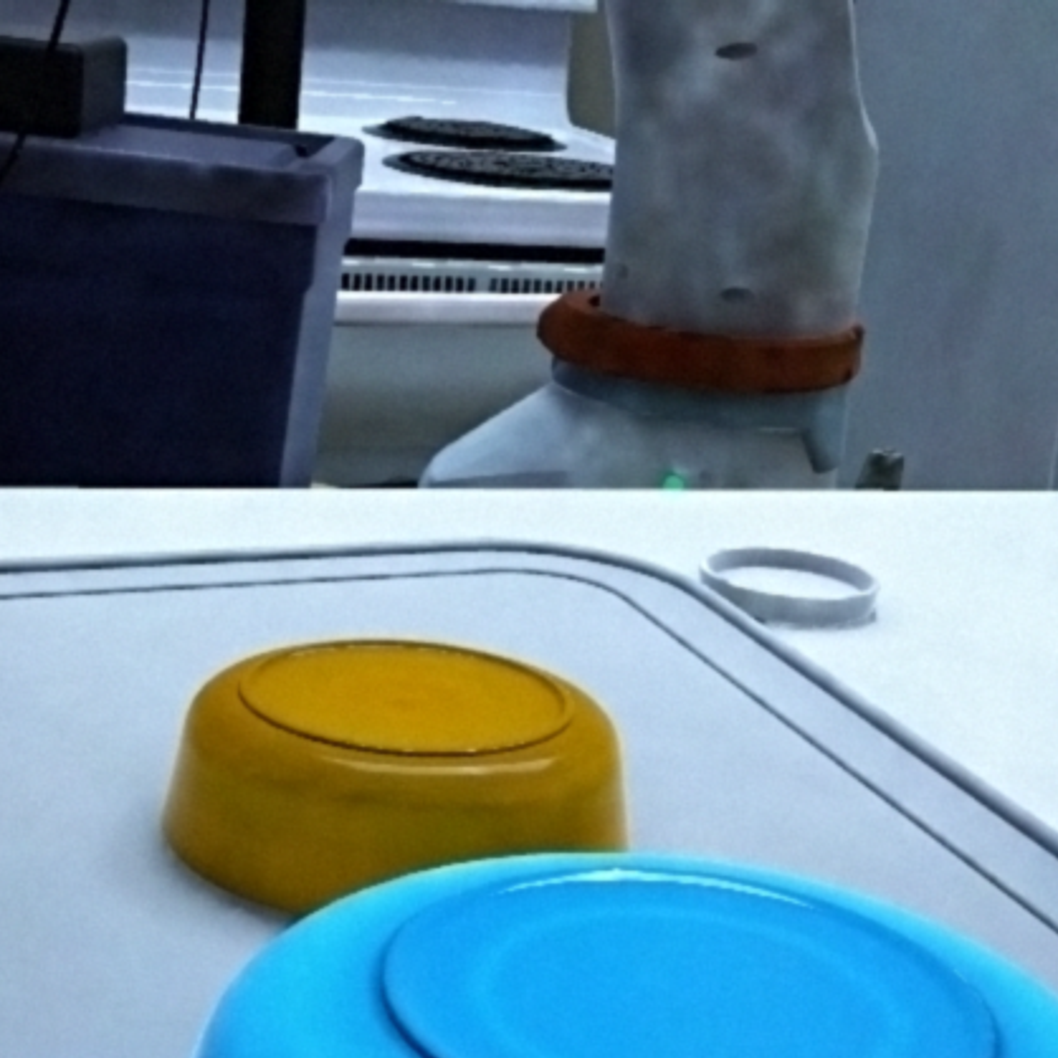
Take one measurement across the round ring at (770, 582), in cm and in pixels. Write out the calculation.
True size ≈ 4.3 cm
Edges: (698, 572), (877, 598)
Apparent size = sqrt((877 - 698)^2 + (598 - 572)^2) = 181 px
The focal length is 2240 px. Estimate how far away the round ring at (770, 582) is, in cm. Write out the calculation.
Depth = focal length * true size / apparent size = 2240 * 4.3 / 181 = 53.2 cm
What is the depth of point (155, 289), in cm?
92.4
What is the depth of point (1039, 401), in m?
1.870
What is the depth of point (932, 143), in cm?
201.0
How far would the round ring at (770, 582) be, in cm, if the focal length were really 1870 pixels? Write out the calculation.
Depth = focal length * true size / apparent size = 1870 * 4.3 / 181 = 44.4 cm
